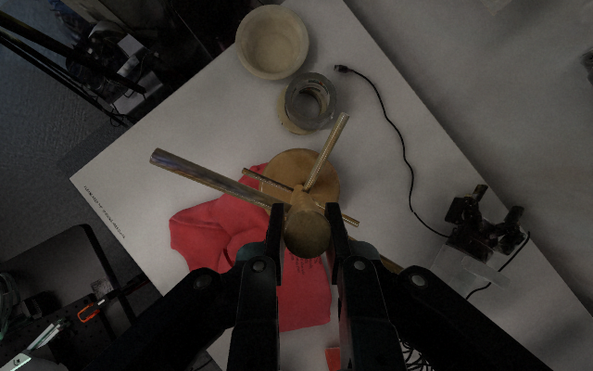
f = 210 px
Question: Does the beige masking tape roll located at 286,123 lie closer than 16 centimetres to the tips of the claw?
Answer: No

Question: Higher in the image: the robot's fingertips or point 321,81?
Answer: Point 321,81

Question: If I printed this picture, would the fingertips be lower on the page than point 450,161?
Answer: Yes

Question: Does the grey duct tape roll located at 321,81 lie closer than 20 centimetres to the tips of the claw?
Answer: No

